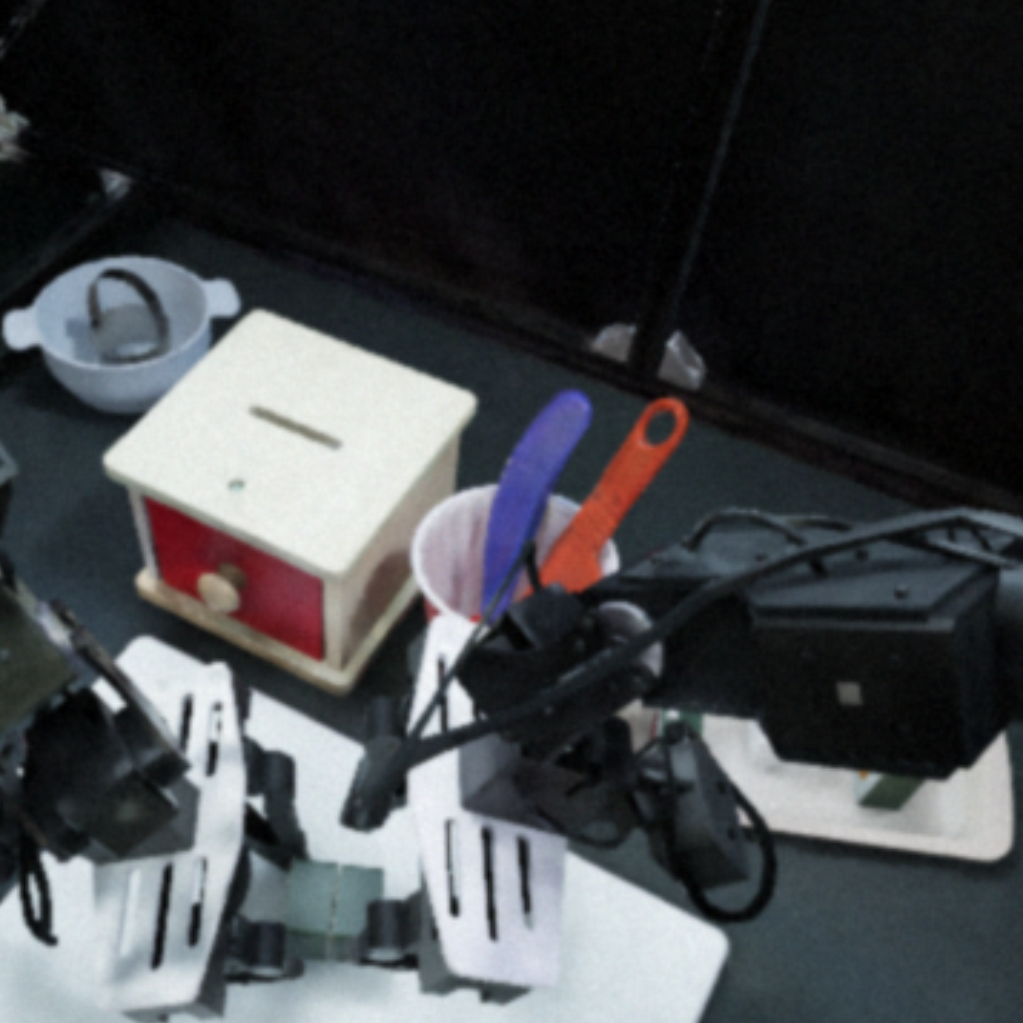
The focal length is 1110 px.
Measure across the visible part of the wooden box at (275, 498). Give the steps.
True size ≈ 18.0 cm
Opposite edges: (210, 629), (351, 346)
Size in pixels = √((351 − 210)² + (629 − 346)²) = 316 px
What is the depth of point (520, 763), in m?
0.376
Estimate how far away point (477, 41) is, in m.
0.667
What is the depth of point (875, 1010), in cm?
52.5
